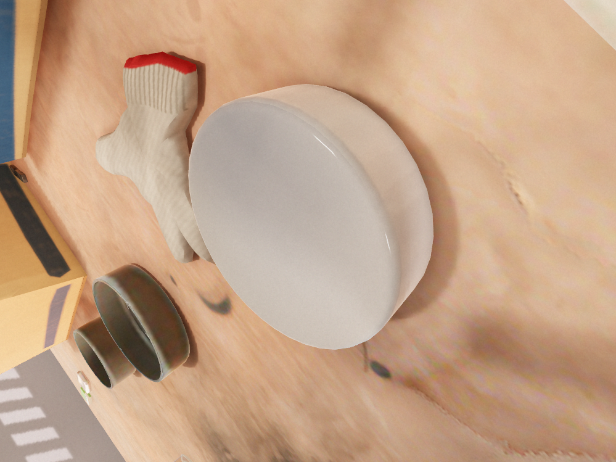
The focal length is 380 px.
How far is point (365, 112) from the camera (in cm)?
14.5
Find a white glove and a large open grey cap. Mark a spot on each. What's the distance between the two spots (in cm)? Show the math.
White glove: at (147, 127), depth ≈ 23.3 cm
Large open grey cap: at (115, 293), depth ≈ 41.3 cm
Difference in the image plane ≈ 18.2 cm
Depth difference = 41.3 − 23.3 = 18.0 cm
Total distance = √(difference in the image plane² + depth difference²) = √(18.2² + 18.0²) = 25.6 cm
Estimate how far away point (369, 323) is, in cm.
14.7
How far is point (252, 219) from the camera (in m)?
0.167
